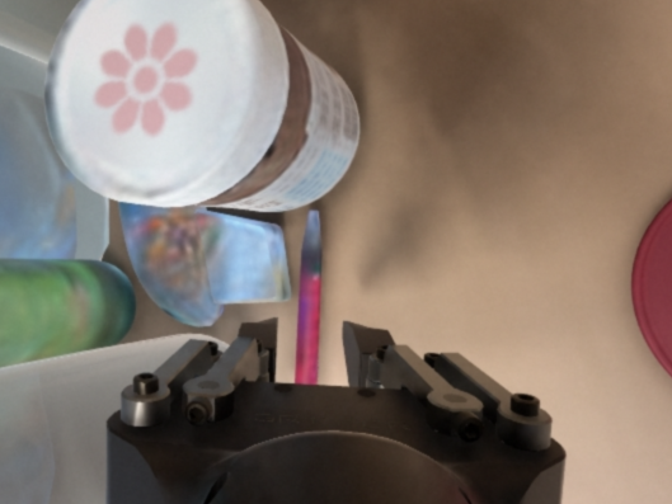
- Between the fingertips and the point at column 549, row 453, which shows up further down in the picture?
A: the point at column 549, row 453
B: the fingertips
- A
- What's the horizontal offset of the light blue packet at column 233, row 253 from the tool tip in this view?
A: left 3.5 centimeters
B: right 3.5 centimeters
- A
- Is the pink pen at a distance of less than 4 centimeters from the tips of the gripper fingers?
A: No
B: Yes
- B
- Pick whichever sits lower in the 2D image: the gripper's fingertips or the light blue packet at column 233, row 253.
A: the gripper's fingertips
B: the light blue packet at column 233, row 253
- A
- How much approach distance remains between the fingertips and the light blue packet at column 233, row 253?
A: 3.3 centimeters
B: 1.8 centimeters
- A
